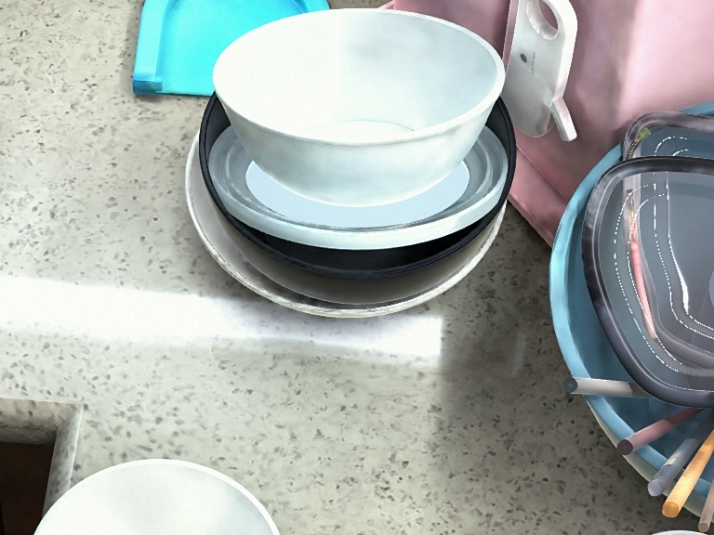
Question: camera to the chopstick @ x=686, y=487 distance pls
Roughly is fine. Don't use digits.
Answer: one hundred twenty-seven centimetres

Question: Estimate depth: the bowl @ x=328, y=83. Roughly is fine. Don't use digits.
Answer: one hundred fifty-two centimetres

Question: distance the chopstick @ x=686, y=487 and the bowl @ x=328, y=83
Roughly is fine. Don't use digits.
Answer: thirty-six centimetres

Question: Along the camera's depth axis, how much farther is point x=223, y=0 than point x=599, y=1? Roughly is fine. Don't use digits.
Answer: twenty-two centimetres

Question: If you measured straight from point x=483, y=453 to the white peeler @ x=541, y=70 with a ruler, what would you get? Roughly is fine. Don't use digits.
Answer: twenty centimetres

